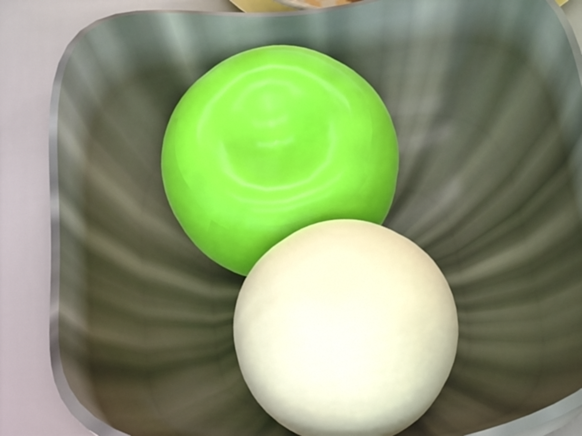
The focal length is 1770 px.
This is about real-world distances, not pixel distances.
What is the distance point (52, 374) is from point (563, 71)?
198 millimetres

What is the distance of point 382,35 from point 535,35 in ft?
0.177

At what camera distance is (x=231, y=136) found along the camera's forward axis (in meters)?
0.562

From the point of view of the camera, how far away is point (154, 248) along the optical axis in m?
0.597

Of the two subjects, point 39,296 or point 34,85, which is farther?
point 34,85

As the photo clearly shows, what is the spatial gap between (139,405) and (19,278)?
0.292 ft

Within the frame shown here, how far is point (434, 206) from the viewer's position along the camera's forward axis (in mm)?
612

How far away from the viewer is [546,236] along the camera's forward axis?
1.901 feet

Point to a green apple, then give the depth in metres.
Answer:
(245,152), 0.561 metres

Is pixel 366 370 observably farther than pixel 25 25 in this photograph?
No

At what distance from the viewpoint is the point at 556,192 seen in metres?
0.582

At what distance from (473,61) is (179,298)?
131mm

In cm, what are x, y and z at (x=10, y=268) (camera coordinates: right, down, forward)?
(-9.8, 1.8, 61.8)

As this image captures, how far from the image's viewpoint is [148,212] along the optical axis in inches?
23.79

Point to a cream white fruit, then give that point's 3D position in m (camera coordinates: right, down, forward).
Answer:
(315, 348), at (0.007, 0.037, 0.506)

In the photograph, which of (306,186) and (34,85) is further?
(34,85)

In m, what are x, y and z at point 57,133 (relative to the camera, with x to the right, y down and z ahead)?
(-0.076, -0.027, 0.574)

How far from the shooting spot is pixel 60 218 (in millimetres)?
563

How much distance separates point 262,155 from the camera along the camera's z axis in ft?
1.845
